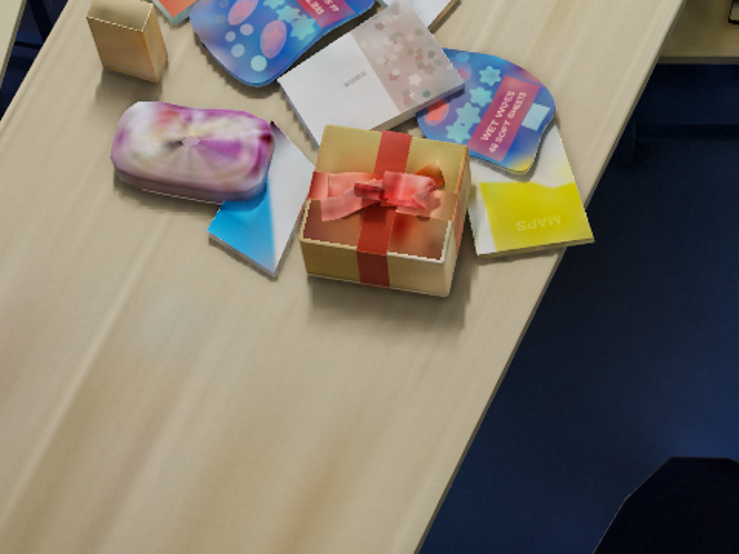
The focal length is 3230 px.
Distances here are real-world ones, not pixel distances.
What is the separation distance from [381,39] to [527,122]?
0.244 m

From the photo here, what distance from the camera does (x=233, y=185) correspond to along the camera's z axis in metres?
4.436

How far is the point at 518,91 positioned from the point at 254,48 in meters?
0.376

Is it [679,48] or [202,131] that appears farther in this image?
[679,48]

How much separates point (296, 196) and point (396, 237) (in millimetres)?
212

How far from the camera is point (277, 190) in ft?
14.676

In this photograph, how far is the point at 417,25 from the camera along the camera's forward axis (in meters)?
4.541

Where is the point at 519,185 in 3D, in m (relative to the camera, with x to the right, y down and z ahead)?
(0.207, -0.126, 4.449)

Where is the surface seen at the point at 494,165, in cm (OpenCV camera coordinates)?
(17.3, -15.4, 445.6)

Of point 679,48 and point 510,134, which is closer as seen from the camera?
point 510,134

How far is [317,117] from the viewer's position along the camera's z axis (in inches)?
176.92

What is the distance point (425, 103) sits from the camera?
449.7 centimetres

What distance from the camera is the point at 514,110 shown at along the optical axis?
176.57 inches

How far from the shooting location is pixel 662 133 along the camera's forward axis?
5171 mm

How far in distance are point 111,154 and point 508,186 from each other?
0.552 m

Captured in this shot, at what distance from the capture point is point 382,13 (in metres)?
4.553
